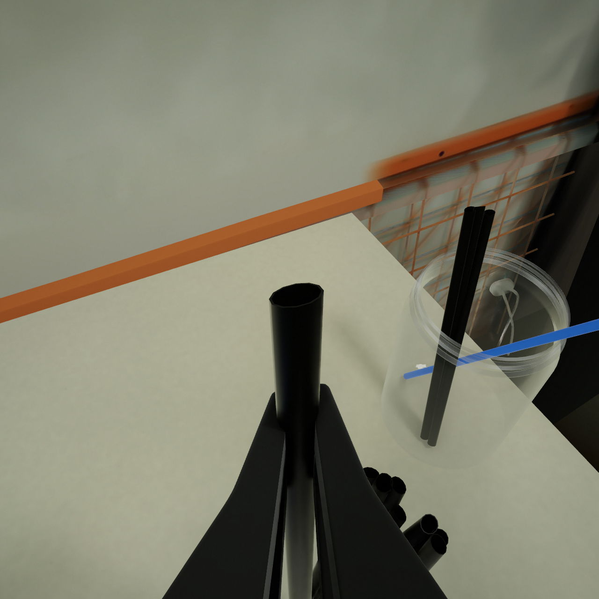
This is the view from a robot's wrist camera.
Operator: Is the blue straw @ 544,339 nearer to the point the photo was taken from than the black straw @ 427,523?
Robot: No.
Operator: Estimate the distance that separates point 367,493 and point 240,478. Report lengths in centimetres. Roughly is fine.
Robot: Approximately 2 cm.
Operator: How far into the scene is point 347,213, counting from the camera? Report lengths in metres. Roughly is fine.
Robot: Approximately 0.75 m.
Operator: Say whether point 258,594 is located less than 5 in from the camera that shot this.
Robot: Yes.
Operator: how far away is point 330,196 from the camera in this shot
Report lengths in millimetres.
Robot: Approximately 725 mm.
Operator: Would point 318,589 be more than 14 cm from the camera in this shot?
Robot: Yes.
